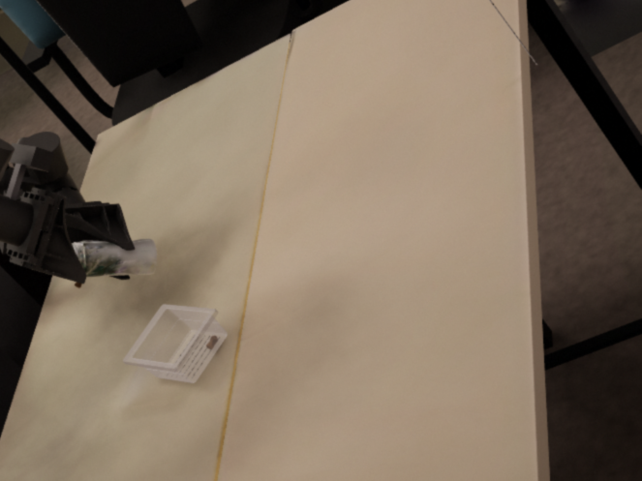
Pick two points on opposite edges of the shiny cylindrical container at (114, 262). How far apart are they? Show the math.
Physical span ≈ 4.4 cm
Edges: (114, 244), (114, 275)
Apparent span = 275 − 244 = 31 px
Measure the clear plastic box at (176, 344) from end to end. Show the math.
Physical span ≈ 10.9 cm
Edges: (155, 376), (202, 307)
Apparent span = √((202 − 155)² + (376 − 307)²) = 83 px
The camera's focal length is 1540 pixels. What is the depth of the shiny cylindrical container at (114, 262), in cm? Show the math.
Depth = focal length × physical span ÷ apparent span = 1540 × 4.4 ÷ 31 = 218.6 cm
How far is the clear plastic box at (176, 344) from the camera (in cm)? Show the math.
Depth = focal length × physical span ÷ apparent span = 1540 × 10.9 ÷ 83 = 202.2 cm
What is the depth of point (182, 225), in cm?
224.8
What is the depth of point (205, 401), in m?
1.895
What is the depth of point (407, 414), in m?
1.650
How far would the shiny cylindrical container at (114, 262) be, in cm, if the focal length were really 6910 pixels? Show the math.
Depth = focal length × physical span ÷ apparent span = 6910 × 4.4 ÷ 31 = 980.8 cm
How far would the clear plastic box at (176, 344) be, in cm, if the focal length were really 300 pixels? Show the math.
Depth = focal length × physical span ÷ apparent span = 300 × 10.9 ÷ 83 = 39.4 cm
